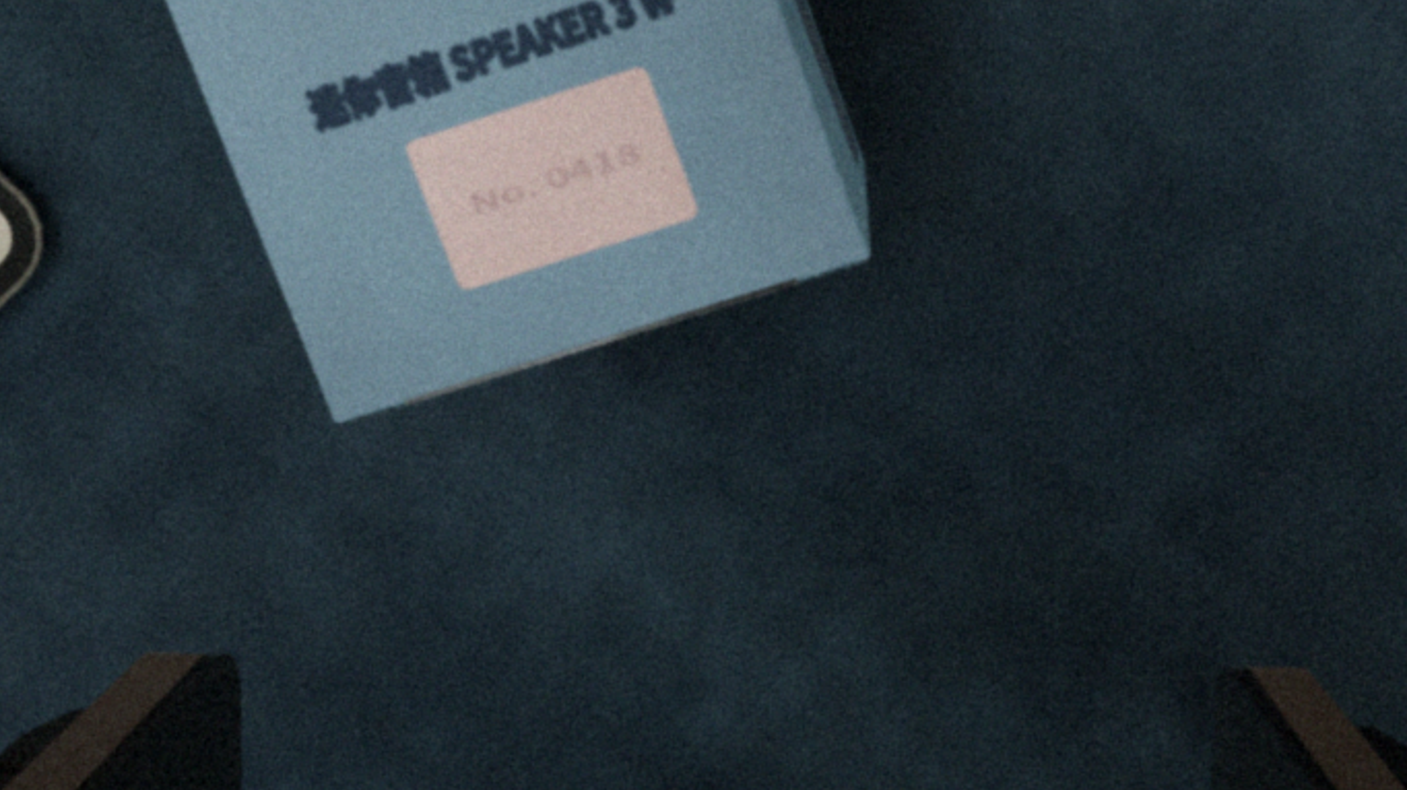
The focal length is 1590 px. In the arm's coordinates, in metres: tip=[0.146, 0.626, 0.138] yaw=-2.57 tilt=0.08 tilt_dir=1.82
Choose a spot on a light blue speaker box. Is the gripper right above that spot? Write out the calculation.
Light blue speaker box: pixel (589, 79)
Going straight down, the gripper lands at: (781, 332)
Gap right in the image ≈ -0.021 m
Gap up in the image ≈ 0.054 m
Image right, in the arm's axes = (cos(yaw), sin(yaw)) = (cos(-2.57), sin(-2.57)) = (-0.841, -0.541)
Image up, in the arm's axes = (-sin(yaw), cos(yaw)) = (0.541, -0.841)
Move = gap right × image right + gap up × image up = -0.021 × (-0.841, -0.541) + 0.054 × (0.541, -0.841) = (0.047, -0.034) m
Goal = tip + move = (0.146, 0.626) + (0.047, -0.034) = (0.193, 0.592) m
Length of the move = √(0.047² + (-0.034)²) = 0.058 m
Lined up (within 0.02 m)? 0.058 ≥ 0.02, so no
